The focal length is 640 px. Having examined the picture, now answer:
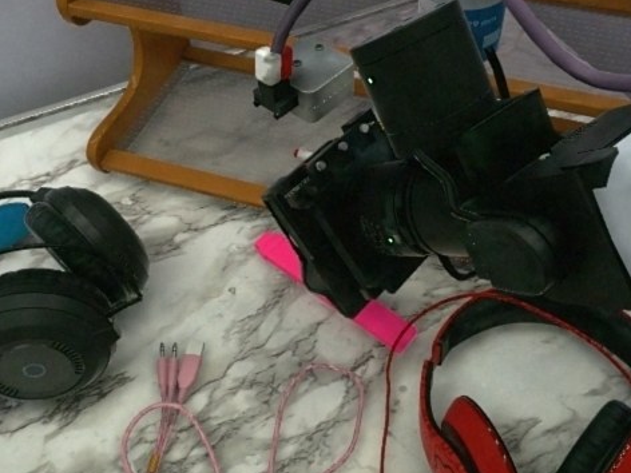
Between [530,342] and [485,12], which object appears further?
[530,342]

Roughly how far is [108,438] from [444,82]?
357mm

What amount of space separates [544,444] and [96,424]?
1.078 ft

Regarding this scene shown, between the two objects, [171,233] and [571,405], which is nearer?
[571,405]

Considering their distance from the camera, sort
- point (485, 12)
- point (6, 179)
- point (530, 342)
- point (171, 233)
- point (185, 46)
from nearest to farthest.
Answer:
point (485, 12), point (530, 342), point (171, 233), point (6, 179), point (185, 46)

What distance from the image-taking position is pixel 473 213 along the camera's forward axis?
0.260 m

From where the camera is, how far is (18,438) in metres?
0.479

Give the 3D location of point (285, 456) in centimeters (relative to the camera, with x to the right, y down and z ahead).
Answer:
(-2.1, 15.8, 45.5)

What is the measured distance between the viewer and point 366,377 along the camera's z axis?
487mm

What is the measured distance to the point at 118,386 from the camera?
19.63 inches

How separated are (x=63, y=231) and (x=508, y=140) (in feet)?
1.073

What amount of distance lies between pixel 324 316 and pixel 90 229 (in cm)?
19.1

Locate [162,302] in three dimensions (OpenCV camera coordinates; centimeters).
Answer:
(-12.8, 5.6, 54.3)

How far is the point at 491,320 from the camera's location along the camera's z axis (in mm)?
484

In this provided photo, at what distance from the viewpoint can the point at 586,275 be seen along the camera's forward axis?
0.765ft

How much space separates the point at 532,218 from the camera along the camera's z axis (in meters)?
0.234

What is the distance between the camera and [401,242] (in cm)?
34.7
